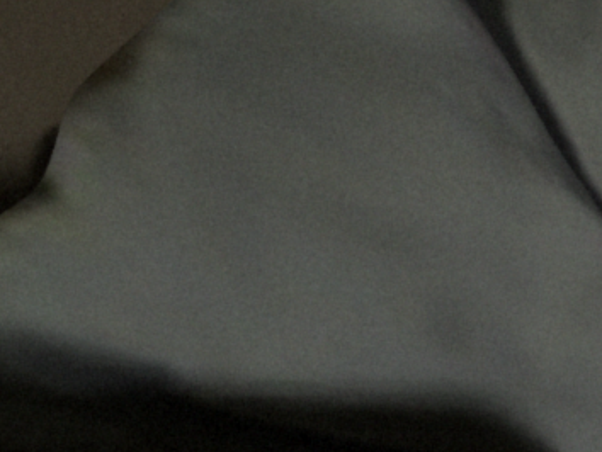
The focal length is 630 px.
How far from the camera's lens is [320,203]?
0.10m

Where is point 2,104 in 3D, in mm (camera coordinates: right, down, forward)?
(-129, -56, 251)

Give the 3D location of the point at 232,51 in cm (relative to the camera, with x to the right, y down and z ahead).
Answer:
(-1.1, -2.8, 9.9)

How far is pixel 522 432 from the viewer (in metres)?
0.11

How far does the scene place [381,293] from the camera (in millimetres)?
105

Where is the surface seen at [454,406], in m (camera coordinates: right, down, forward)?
(0.028, 0.032, 0.109)

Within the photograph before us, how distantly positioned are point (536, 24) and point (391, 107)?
42 millimetres

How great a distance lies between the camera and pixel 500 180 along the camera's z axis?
0.11 meters

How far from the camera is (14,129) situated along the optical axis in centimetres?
25.4

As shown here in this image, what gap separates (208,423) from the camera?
115mm

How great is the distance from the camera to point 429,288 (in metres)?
0.11

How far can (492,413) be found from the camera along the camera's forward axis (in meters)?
0.11

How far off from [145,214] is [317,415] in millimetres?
47

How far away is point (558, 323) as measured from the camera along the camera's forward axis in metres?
0.11
